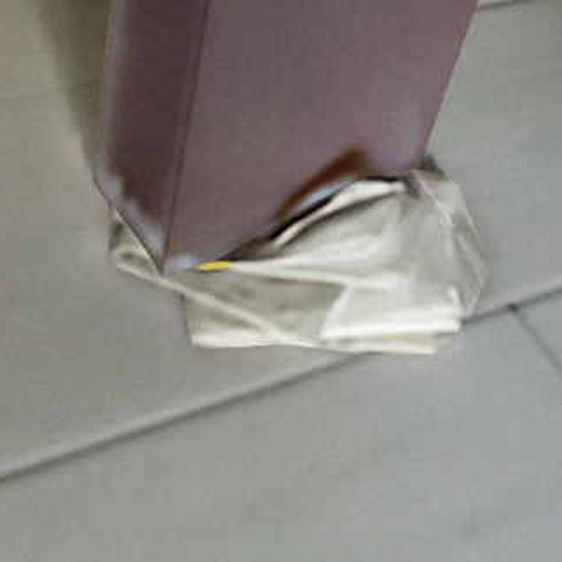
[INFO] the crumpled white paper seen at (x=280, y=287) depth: 18.2 in
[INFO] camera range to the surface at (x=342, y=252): 18.5 in
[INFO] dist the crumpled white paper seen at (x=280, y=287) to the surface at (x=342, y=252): 1.0 in
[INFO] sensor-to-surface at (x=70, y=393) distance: 16.9 in
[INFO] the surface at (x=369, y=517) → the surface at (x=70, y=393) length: 4.1 in
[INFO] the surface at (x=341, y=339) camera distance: 18.1 in
